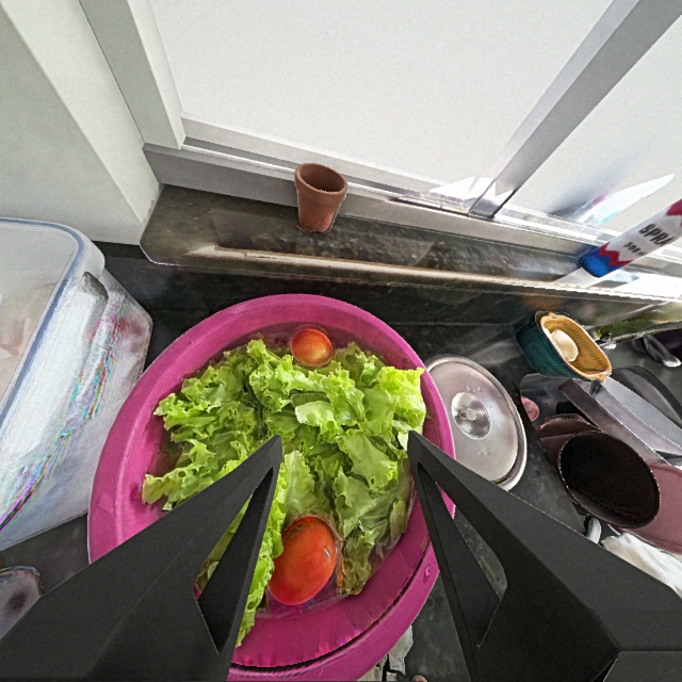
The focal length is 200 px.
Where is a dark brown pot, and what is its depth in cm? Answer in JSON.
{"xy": [603, 460], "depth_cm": 36.9}
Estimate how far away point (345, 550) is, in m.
0.174
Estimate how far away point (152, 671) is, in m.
0.037
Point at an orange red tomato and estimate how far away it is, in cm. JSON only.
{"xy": [314, 353], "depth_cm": 23.9}
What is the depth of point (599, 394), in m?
0.509
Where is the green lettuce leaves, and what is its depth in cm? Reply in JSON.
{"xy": [311, 411], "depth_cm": 19.9}
